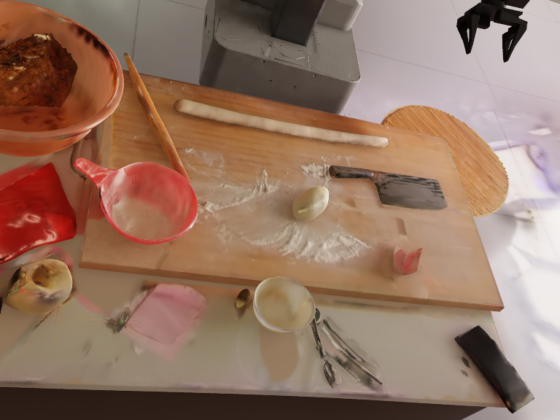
Question: Is the small pastry located at [33, 292] at less than 200 cm from the camera?
(A) Yes
(B) No
Answer: (A) Yes

Question: Find the depth of the red packet located at [41, 198].
(A) 28.2 cm
(B) 97.3 cm
(C) 52.4 cm
(D) 180.7 cm
Answer: (B) 97.3 cm

Question: what is distance of the long pale dough rope located at [208, 109] to the camera
(A) 121.4 cm
(B) 30.4 cm
(C) 60.8 cm
Answer: (A) 121.4 cm

Question: How far does the camera sit from the pale oval dough ball located at [301, 204]?
(A) 79.0 cm
(B) 113.0 cm
Answer: (B) 113.0 cm

Question: Find the depth of the wooden rolling pin located at [172, 157].
(A) 109.5 cm
(B) 232.6 cm
(C) 51.5 cm
Answer: (A) 109.5 cm

